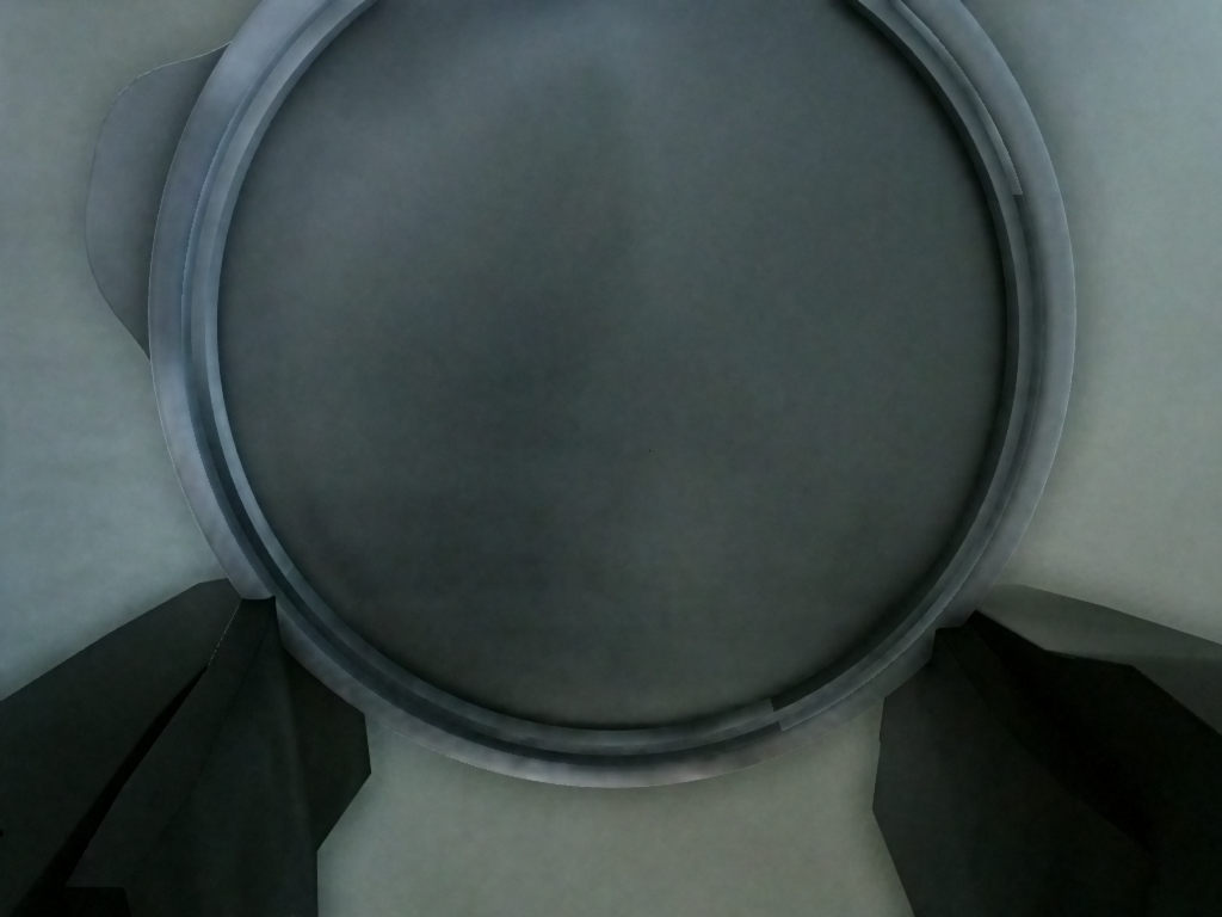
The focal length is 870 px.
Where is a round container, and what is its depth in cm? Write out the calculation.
Location: (621, 312)
Opposite edges: (155, 394), (1068, 394)
Size in pixels = 1068 - 155 = 913 px
Real size ~ 6.3 cm
Distance from the camera = focal length * real size / size in pixels = 870 * 6.3 / 913 = 6.0 cm
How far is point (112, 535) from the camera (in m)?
0.10
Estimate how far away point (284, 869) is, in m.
0.07
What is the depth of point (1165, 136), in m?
0.08
